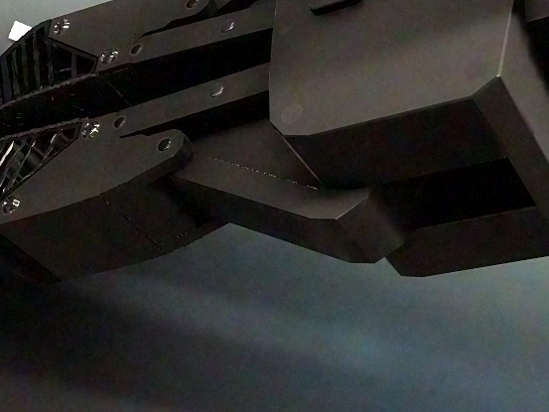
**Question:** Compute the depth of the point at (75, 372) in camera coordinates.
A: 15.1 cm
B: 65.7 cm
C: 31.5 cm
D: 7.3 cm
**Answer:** C

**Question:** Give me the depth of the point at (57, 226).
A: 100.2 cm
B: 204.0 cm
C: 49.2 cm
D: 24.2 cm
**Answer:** D

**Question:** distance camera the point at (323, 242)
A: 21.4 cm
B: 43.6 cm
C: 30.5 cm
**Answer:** A

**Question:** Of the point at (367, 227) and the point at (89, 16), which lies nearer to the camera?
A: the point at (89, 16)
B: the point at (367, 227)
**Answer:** B

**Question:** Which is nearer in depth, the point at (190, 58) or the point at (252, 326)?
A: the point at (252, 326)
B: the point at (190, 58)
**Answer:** B

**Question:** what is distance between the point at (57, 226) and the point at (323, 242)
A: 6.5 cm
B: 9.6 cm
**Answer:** A

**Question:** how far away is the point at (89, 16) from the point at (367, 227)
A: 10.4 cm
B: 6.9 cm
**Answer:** A

